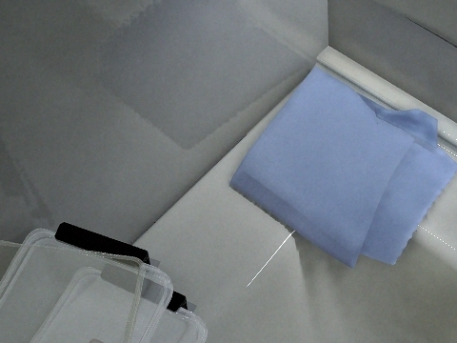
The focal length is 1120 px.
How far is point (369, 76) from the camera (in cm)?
107.9
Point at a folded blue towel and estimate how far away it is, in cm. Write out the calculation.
Position in the image: (336, 191)
Edge pixels: (276, 114), (424, 215)
Span in pixels = sqrt((424 - 276)**2 + (215 - 114)**2) = 179 px
True span ~ 17.0 cm
Distance = focal length * true span / span in pixels = 1120 * 17.0 / 179 = 106.4 cm
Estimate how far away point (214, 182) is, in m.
1.05
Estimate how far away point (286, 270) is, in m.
1.02
